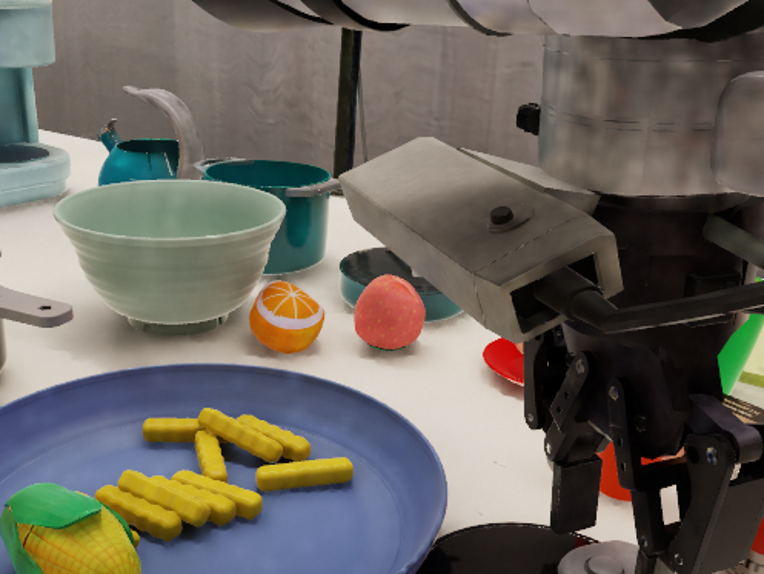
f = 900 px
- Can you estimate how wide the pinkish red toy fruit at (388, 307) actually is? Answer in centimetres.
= 5.1
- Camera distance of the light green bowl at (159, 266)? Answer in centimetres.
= 61.0
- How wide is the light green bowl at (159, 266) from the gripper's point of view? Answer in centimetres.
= 13.2
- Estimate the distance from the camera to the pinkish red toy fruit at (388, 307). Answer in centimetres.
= 63.4
